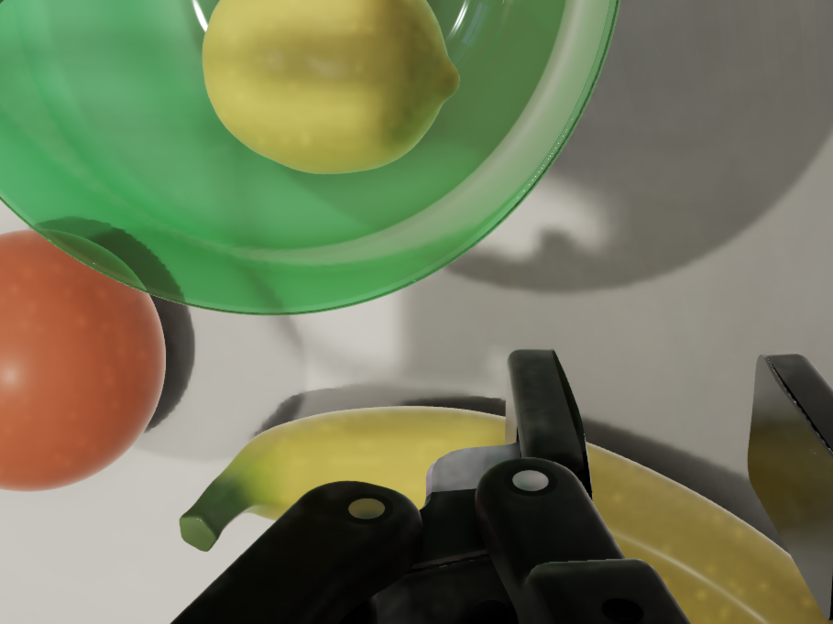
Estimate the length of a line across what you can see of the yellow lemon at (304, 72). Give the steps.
Physical size ≈ 5.8 cm
Edges: (214, 109), (437, 20)
Size in pixels = sqrt((437 - 214)^2 + (109 - 20)^2) = 240 px
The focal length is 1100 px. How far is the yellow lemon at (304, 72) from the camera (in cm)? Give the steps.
Distance from the camera = focal length * physical size / size in pixels = 1100 * 5.8 / 240 = 26.6 cm
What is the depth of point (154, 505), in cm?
35.6
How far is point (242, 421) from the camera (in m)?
0.343
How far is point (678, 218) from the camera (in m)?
0.305
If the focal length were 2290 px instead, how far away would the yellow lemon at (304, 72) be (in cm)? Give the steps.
Distance from the camera = focal length * physical size / size in pixels = 2290 * 5.8 / 240 = 55.3 cm
